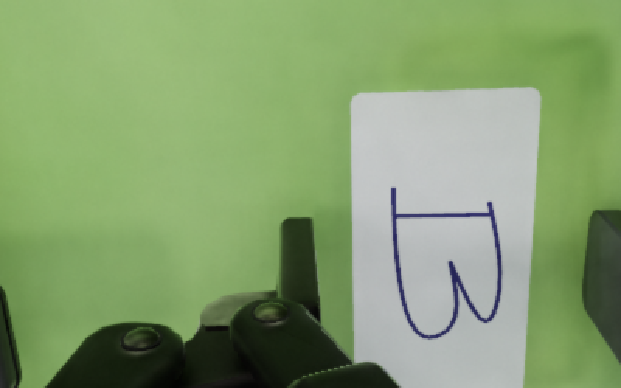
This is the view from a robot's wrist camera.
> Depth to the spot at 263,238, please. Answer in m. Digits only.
0.176
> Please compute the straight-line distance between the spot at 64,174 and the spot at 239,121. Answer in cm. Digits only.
3.9
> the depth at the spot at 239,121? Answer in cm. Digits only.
16.8
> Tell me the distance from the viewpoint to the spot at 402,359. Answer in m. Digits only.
0.182
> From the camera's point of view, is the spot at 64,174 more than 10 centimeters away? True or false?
True
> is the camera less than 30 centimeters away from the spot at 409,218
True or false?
True
